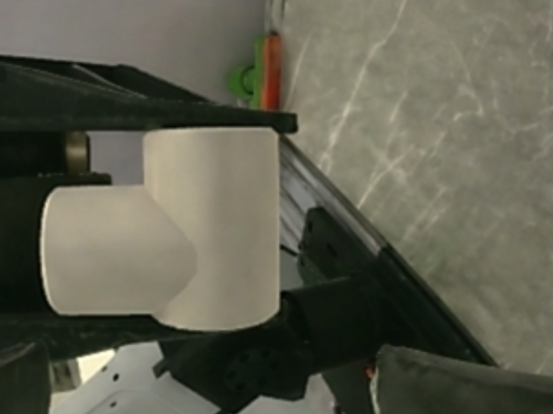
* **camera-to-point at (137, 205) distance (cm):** 12.4
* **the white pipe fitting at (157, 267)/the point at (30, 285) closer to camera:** white pipe fitting at (157, 267)
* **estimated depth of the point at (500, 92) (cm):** 26.5
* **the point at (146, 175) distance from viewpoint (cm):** 12.9
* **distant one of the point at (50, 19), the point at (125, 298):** point at (50, 19)
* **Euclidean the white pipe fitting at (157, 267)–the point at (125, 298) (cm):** 1.2
